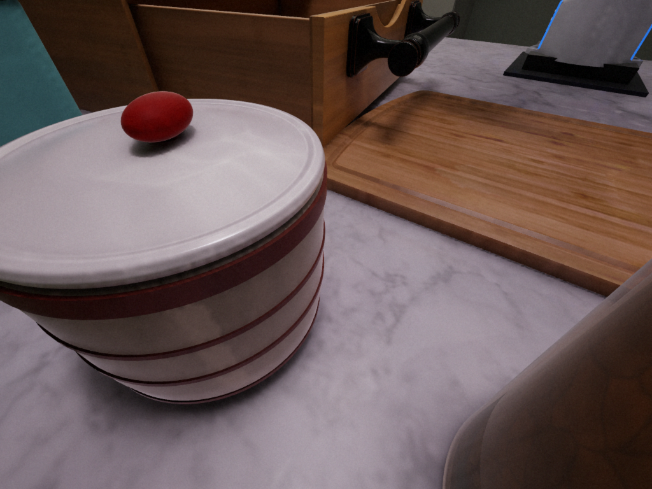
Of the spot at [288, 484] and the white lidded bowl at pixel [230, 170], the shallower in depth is the white lidded bowl at pixel [230, 170].
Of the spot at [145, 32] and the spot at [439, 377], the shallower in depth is the spot at [439, 377].
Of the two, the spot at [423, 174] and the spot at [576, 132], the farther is the spot at [576, 132].
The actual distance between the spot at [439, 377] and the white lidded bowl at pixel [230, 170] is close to 128 millimetres.
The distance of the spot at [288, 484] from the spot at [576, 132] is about 428 millimetres.
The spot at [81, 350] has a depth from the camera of 79 millimetres.
